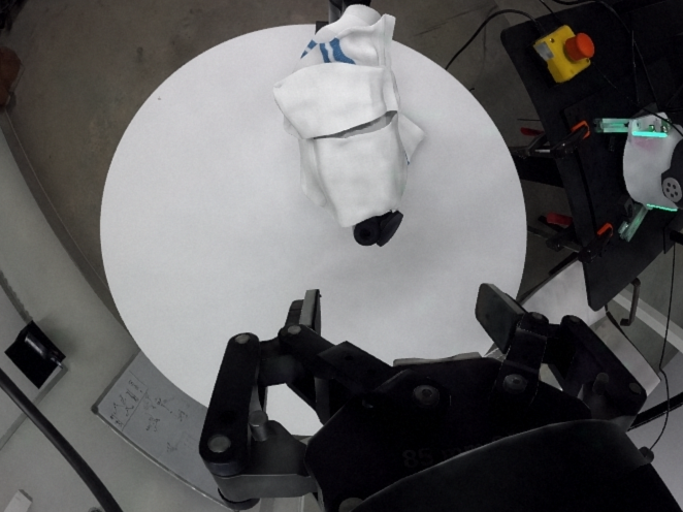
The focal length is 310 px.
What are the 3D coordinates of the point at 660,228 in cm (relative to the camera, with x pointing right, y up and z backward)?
(77.9, 7.4, -47.0)

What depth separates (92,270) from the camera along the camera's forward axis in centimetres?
126.8

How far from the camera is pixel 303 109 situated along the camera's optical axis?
229 mm

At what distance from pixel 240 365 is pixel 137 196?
0.560 metres

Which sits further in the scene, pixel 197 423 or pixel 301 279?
pixel 197 423

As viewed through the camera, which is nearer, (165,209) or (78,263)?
(165,209)

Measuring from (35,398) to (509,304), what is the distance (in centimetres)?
139.8

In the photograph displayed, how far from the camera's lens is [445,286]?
57.9cm

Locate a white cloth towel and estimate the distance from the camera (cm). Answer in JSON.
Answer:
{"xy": [355, 105], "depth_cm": 22.1}

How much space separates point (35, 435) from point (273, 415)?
0.957 meters

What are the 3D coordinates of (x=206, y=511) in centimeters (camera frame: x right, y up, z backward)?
(-63.1, -121.9, -103.0)

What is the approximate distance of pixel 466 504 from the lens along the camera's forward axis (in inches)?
1.15

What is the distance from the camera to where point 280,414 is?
26.77 inches

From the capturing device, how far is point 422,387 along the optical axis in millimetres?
68

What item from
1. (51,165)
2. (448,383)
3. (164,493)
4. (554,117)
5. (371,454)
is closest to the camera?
(371,454)

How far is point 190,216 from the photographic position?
51.6 centimetres

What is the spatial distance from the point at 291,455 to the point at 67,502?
1322 mm

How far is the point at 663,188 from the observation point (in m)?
0.309

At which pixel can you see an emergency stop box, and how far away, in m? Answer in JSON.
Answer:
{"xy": [568, 52], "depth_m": 0.300}
